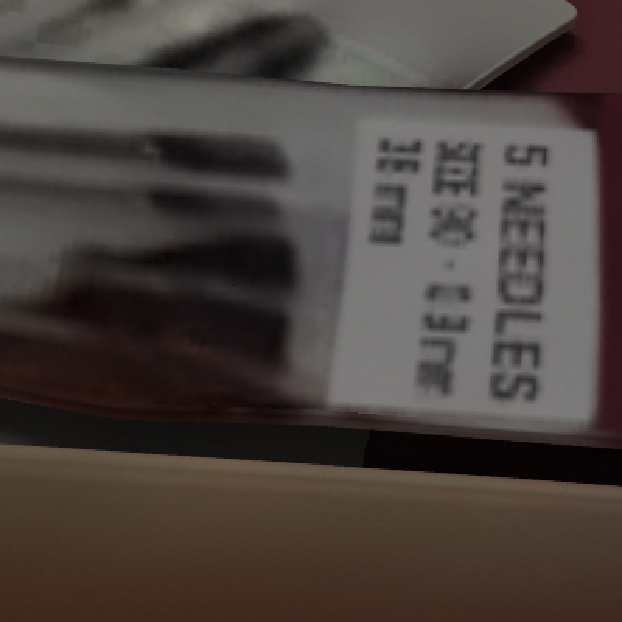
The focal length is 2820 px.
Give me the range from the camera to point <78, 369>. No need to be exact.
11in
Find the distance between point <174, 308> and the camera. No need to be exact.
11in
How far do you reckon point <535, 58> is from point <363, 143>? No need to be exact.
2in
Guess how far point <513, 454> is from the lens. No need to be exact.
11in
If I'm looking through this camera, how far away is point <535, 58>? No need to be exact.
14in
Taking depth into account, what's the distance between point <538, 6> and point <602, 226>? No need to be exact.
2in
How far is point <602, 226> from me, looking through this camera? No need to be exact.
12in
